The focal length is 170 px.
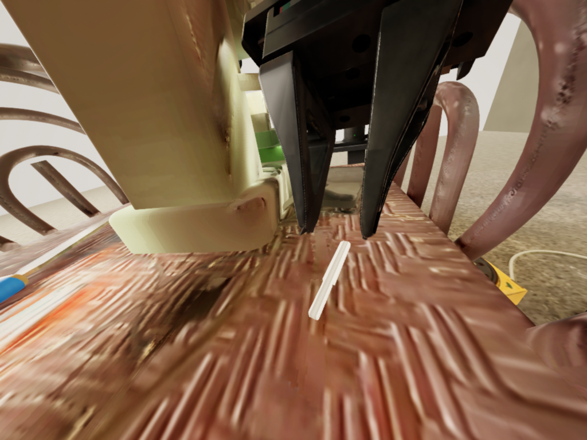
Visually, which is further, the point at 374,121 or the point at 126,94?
the point at 126,94

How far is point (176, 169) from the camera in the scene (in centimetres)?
13.3

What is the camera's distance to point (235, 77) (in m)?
0.160

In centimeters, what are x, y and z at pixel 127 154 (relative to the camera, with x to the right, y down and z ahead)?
(-12.9, -5.1, 13.2)

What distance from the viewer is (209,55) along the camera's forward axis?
12.2 centimetres

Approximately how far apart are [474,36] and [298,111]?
70mm

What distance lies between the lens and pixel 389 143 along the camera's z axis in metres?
0.060

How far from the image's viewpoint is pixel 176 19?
0.094m

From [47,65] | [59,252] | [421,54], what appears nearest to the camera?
[421,54]

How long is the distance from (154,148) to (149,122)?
0.67 inches

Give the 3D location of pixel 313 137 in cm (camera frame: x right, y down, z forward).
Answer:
(1.3, -5.4, 11.2)

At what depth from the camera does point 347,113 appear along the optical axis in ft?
0.343

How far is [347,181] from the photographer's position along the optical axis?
24.2 cm

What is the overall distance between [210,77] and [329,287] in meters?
0.163

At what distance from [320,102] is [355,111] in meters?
0.023

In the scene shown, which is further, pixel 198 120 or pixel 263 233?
pixel 263 233

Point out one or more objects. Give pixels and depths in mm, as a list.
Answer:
- blue handled file (12,282): 135 mm
- white stepped rod (323,298): 93 mm
- white power cord (512,260): 501 mm

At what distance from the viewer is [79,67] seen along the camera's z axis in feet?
0.352
